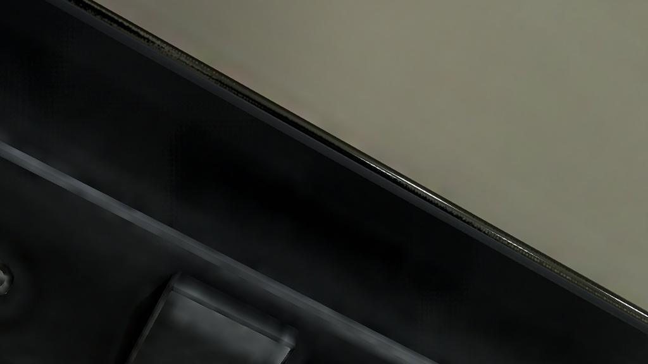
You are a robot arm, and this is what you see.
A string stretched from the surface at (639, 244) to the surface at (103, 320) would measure 9.3 cm.
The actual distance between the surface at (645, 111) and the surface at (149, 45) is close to 7.7 cm.
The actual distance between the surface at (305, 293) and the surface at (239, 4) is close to 4.7 cm.
